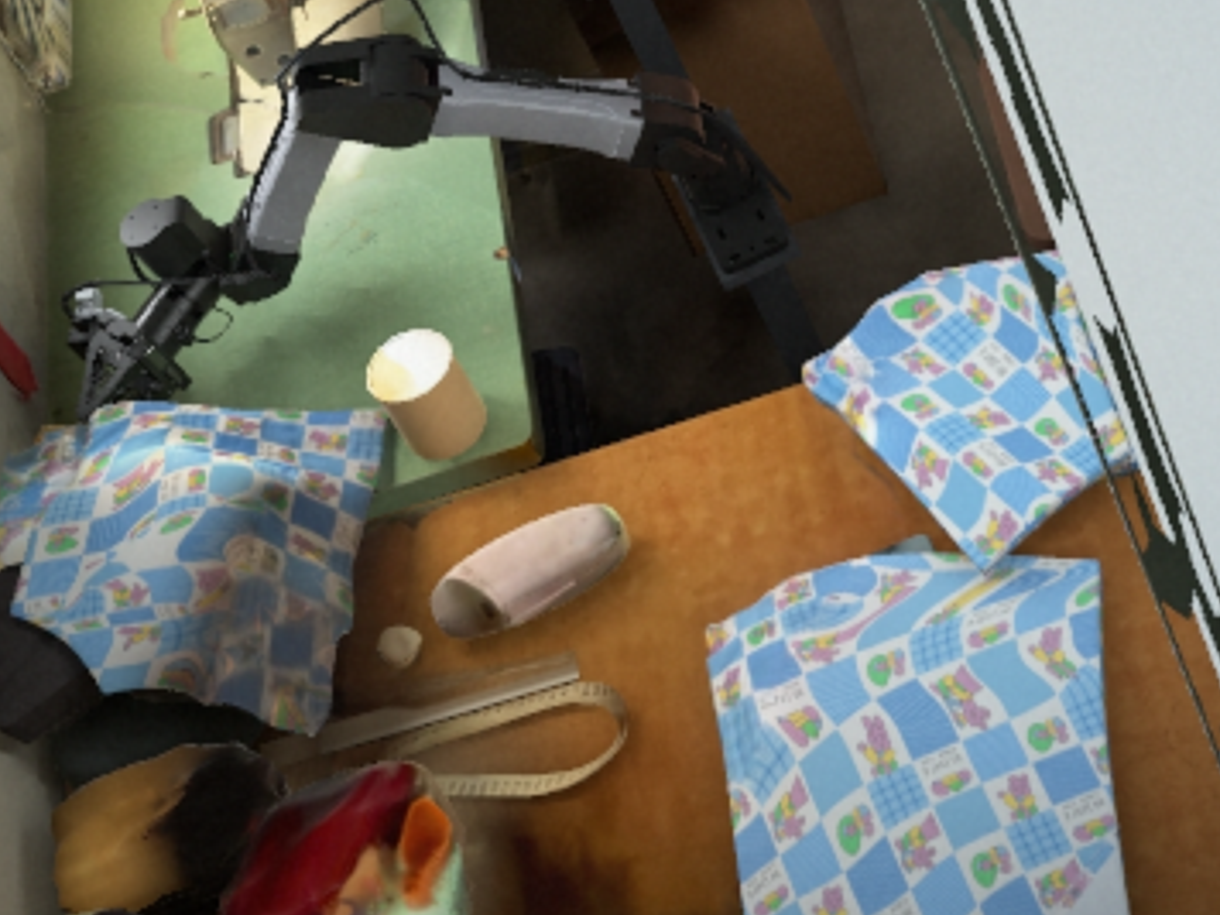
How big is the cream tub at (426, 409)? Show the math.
Physical size ≈ 12.2 cm
Edge pixels: (393, 339), (459, 452)
Size in the image = sqrt((459 - 393)^2 + (452 - 339)^2) = 131 px
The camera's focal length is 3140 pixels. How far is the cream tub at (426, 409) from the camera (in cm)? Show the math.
Distance from the camera = focal length * physical size / size in the image = 3140 * 12.2 / 131 = 292.4 cm
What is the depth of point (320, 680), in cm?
277.1
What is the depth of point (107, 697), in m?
2.868
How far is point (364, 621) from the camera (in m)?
2.888
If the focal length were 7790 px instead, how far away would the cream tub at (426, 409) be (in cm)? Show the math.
Distance from the camera = focal length * physical size / size in the image = 7790 * 12.2 / 131 = 725.5 cm
